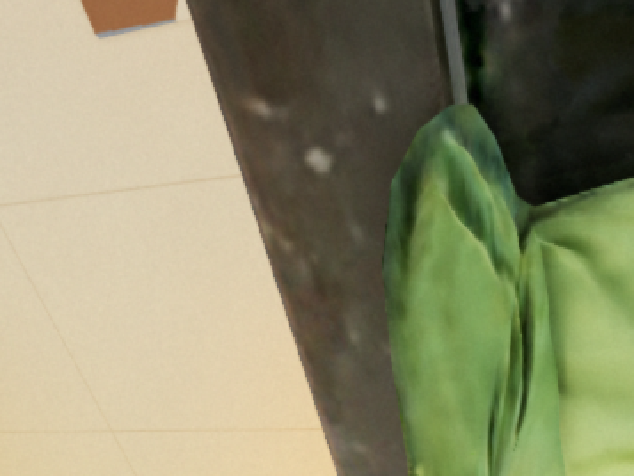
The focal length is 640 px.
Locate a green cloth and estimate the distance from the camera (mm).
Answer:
(579, 295), 134 mm

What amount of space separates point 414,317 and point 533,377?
0.178 feet

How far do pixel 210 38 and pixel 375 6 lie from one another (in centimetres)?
3.2

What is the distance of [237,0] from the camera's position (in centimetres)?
12.3

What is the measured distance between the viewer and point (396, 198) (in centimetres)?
8.5

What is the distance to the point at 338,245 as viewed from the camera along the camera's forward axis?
13.9cm

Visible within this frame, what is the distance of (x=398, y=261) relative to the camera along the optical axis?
0.279ft

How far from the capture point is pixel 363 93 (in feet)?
0.402

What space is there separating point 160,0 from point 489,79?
3.591ft

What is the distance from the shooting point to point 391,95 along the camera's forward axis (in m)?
0.121

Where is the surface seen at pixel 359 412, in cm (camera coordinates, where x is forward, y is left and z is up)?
(15.8, -1.1, -4.4)

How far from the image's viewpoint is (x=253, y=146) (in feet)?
0.443

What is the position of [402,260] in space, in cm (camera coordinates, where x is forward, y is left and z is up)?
(8.6, -1.2, -0.3)

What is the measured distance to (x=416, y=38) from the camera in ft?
0.377

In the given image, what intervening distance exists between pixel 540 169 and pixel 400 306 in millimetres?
66
